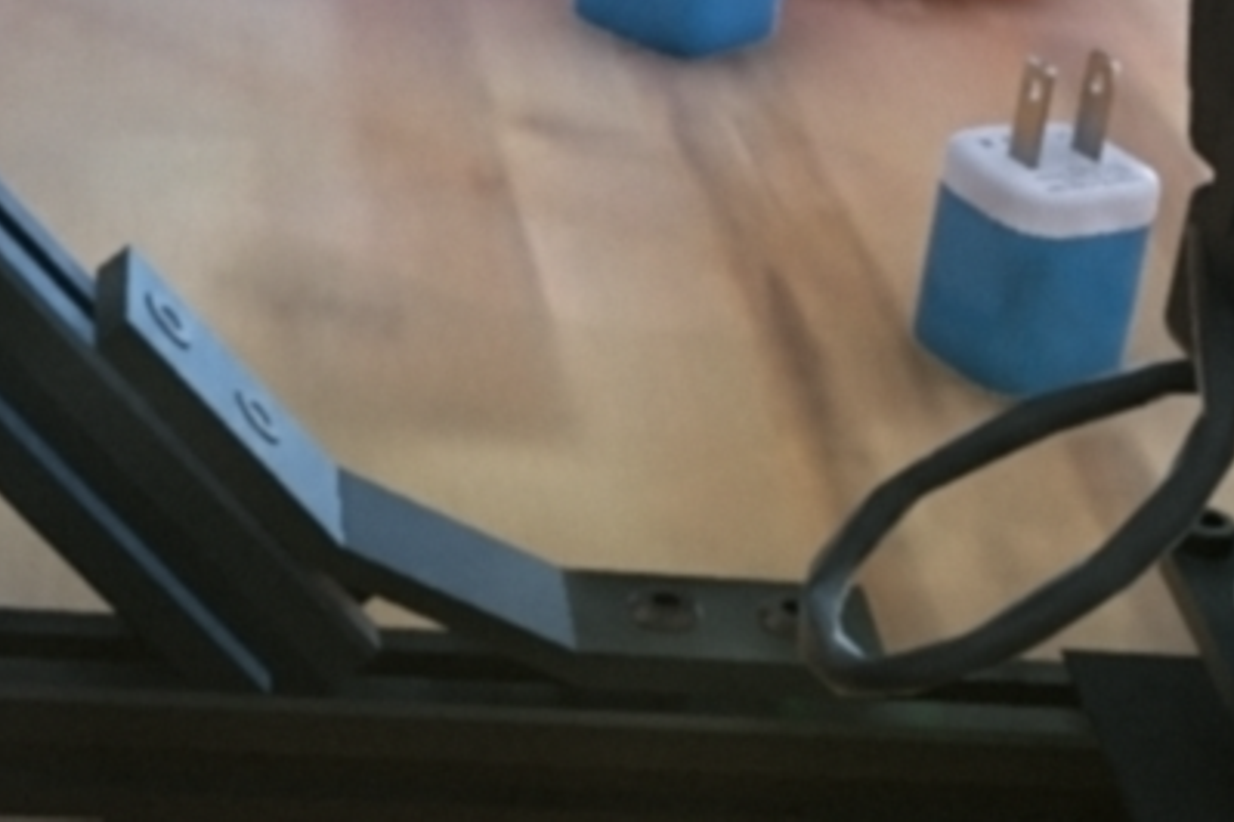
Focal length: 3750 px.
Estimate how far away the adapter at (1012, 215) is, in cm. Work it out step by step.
Real size ~ 3.4 cm
Opposite edges: (934, 200), (1149, 243)
Size in the image = sqrt((1149 - 934)**2 + (243 - 200)**2) = 219 px
Depth = focal length * real size / size in the image = 3750 * 3.4 / 219 = 58.2 cm
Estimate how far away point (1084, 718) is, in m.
0.46
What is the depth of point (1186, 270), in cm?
40.7
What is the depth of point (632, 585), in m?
0.46
